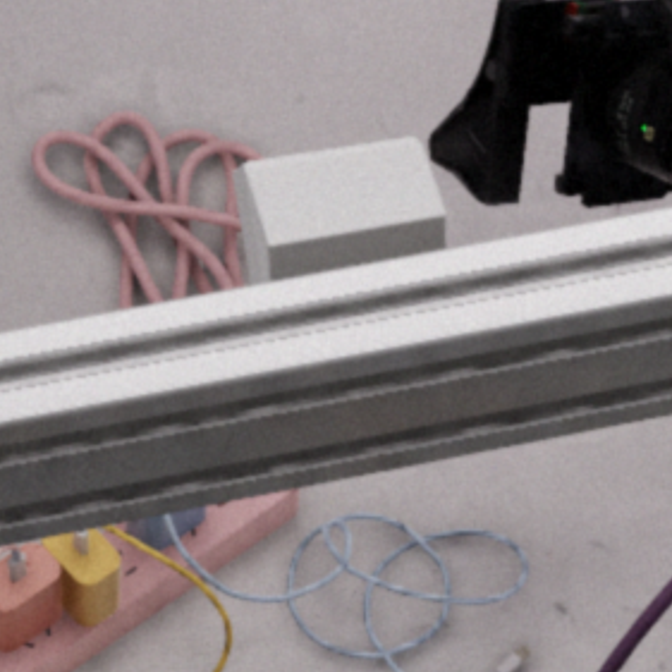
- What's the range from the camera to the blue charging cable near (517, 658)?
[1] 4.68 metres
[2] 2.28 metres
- [2]
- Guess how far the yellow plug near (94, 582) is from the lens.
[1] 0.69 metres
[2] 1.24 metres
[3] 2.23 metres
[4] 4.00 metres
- [3]
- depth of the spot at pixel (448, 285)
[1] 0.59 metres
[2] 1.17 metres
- [2]
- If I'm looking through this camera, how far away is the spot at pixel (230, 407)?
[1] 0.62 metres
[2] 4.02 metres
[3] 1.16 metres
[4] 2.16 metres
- [3]
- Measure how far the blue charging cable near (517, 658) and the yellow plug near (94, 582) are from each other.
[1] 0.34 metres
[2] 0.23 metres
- [2]
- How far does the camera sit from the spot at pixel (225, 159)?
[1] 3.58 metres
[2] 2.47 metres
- [2]
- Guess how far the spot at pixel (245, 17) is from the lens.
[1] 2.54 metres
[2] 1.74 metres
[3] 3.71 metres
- [1]
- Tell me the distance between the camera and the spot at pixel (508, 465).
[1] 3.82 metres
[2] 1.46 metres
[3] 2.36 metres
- [3]
